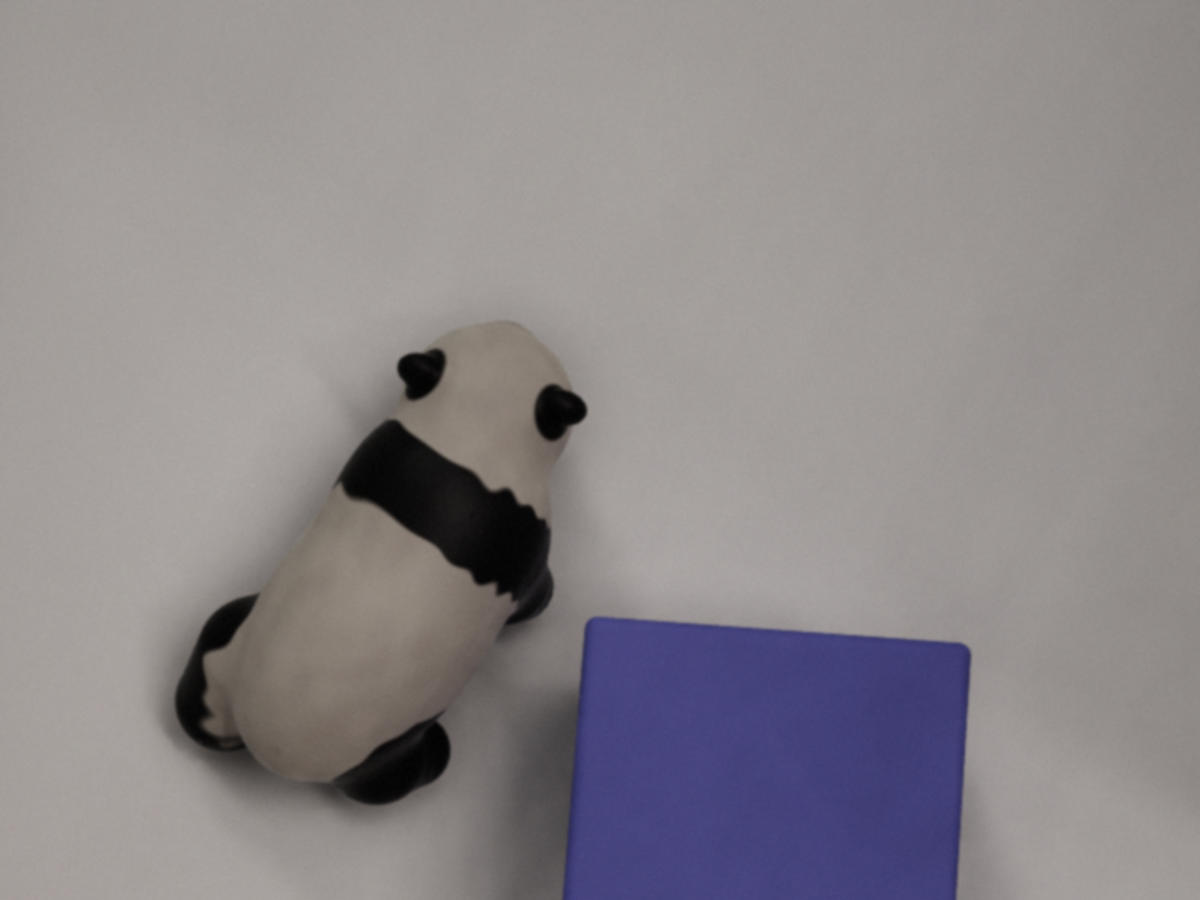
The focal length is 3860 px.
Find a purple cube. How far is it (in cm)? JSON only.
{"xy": [735, 866], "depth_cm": 58.2}
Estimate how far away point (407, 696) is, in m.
0.606
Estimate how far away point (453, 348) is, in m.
0.617
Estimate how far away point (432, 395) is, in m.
0.614
